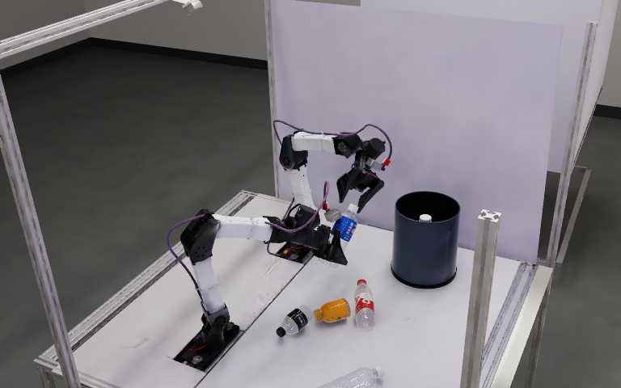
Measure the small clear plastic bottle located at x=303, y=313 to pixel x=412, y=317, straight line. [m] 0.36 metres
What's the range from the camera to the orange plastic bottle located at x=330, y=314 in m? 2.13 metres, roughly.
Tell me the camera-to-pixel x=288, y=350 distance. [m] Depth: 2.06 metres.
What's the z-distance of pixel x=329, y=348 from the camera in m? Its depth is about 2.06 metres.
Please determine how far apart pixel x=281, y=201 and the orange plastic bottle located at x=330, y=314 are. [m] My estimate is 0.84 metres.
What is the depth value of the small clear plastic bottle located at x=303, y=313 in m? Looks like 2.11 metres.
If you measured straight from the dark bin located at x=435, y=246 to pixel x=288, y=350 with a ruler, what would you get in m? Looks like 0.60 metres.
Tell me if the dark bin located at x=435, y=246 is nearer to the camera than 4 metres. yes
